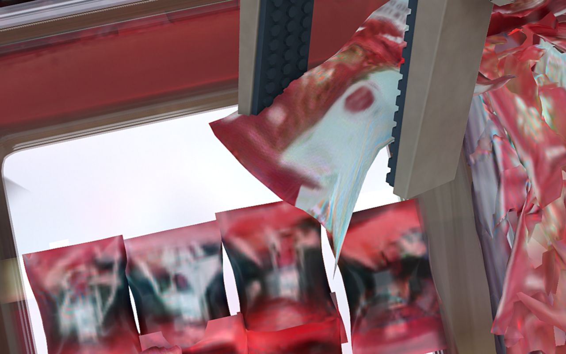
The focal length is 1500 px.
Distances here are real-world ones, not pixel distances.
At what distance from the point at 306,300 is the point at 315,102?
0.691ft

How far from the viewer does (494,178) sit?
48.5cm

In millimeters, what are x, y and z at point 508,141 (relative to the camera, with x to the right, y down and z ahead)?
(73, -12, 489)

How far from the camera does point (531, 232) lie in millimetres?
464

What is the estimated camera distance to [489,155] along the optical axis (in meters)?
0.487

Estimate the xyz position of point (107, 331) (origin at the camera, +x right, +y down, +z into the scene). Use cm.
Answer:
(-7.0, 6.1, 59.5)

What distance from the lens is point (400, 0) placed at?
1.404ft

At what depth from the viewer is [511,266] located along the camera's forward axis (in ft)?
1.515

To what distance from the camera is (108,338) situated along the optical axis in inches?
23.43

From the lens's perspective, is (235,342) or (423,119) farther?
(235,342)

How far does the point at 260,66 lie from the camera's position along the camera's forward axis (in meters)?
0.397

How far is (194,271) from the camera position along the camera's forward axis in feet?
1.977

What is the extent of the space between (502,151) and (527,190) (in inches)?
0.72

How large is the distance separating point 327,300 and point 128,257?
82mm

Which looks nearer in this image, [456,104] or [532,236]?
[456,104]

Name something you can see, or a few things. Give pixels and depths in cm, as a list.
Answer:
- candy packet (183, 303): 59.7 cm

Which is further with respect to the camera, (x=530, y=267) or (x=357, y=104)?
(x=530, y=267)

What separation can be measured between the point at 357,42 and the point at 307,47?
1.7 cm
